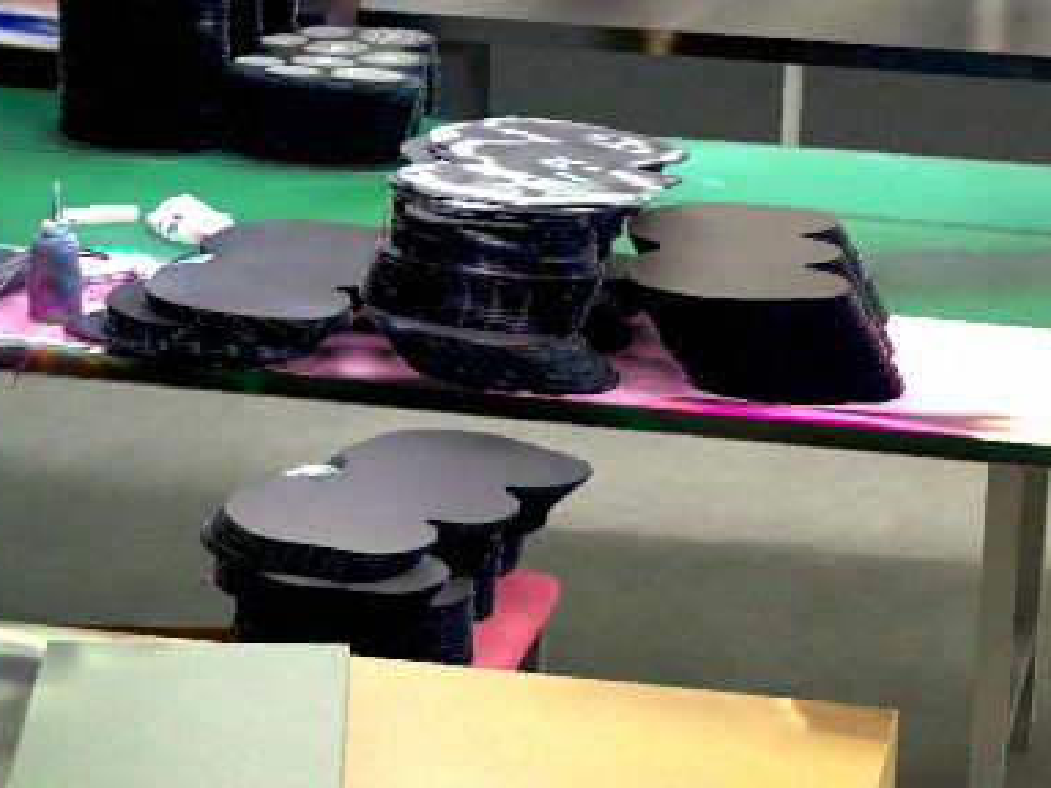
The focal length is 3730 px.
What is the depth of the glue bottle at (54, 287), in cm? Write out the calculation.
Physical size ≈ 10.4 cm
Opposite edges: (54, 238), (54, 325)
Size in the image = 325 - 238 = 87 px
Depth = focal length * physical size / size in the image = 3730 * 10.4 / 87 = 445.9 cm
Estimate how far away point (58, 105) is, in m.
5.40
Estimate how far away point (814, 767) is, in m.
3.37
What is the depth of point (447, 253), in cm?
423.0
